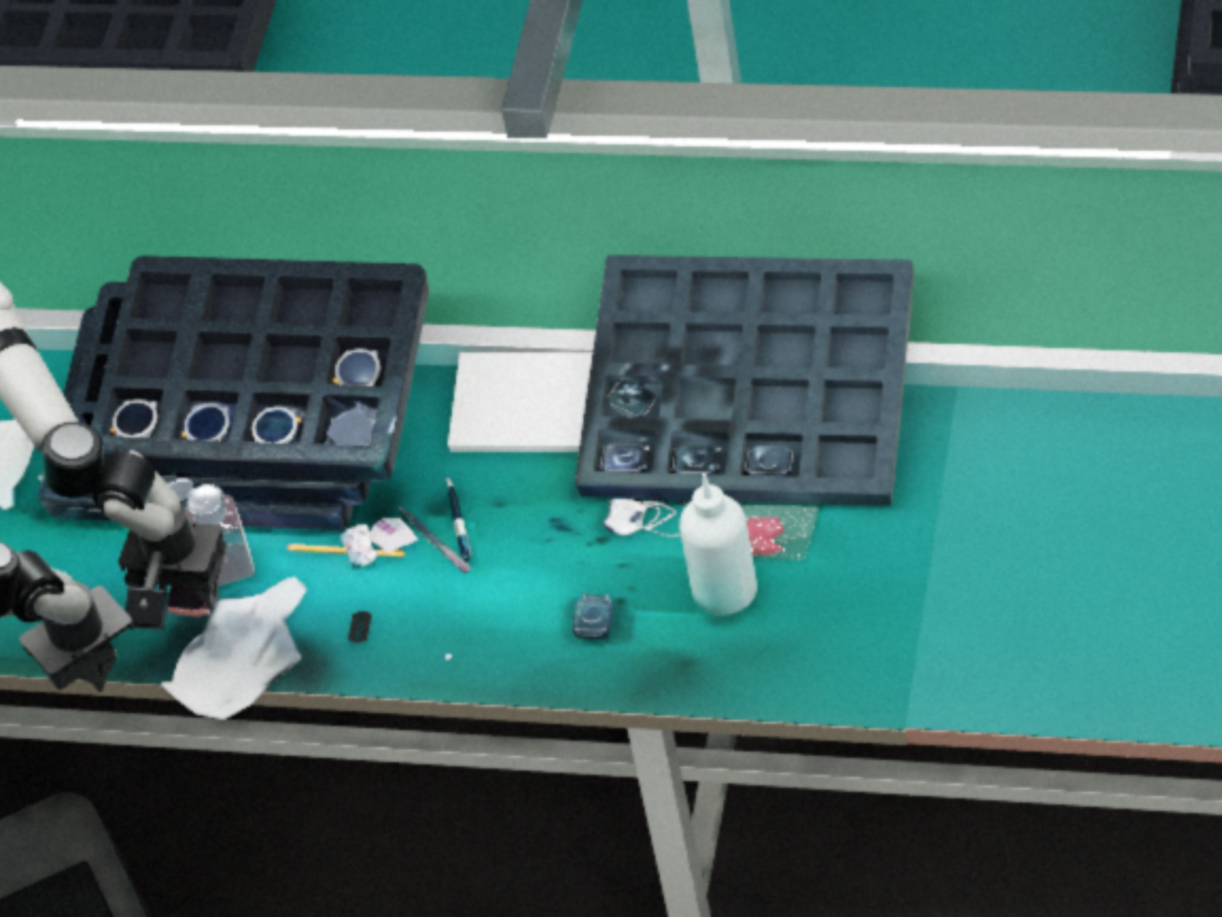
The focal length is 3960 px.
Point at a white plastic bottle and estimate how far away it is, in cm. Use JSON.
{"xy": [728, 567], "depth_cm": 424.8}
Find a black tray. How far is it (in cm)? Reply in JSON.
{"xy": [211, 306], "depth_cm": 454.0}
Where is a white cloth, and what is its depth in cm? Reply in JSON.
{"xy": [230, 684], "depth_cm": 433.6}
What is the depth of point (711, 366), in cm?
446.3
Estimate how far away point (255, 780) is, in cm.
519.9
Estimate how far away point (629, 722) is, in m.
4.252
